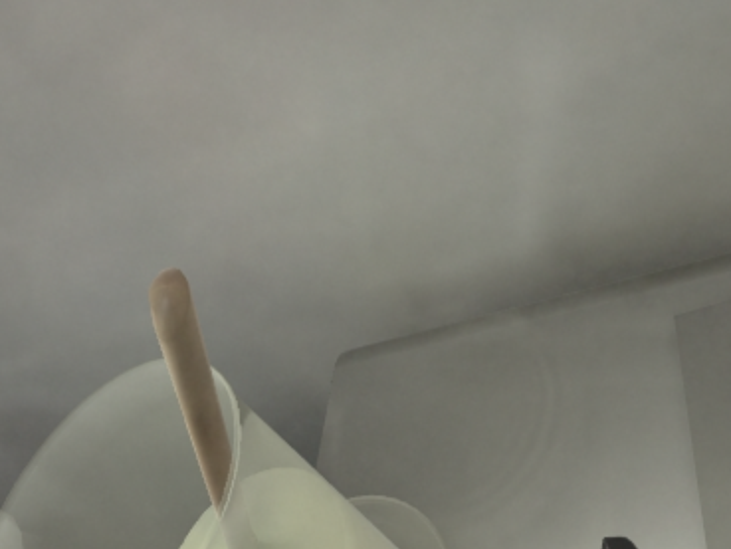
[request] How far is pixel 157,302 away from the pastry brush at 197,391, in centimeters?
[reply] roughly 3.0 centimeters
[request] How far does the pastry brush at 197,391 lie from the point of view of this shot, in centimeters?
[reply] roughly 20.7 centimeters
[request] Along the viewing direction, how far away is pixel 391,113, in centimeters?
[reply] roughly 35.4 centimeters
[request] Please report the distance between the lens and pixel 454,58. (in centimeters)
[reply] roughly 32.5 centimeters
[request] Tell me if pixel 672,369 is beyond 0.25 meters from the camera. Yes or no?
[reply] yes
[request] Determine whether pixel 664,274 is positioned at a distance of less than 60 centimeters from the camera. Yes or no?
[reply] yes
